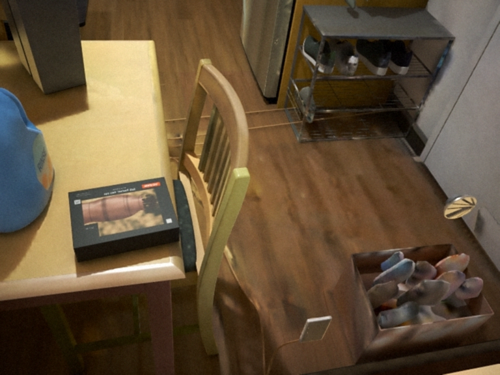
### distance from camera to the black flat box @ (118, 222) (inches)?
That's 32.8in.

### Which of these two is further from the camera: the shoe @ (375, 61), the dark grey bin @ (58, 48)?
Probably the shoe.

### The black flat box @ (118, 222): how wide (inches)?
About 7.6in across.

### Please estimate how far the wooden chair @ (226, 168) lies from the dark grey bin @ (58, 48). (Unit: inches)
Estimated: 20.6in.

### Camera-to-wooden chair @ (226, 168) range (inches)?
About 42.6in from the camera.

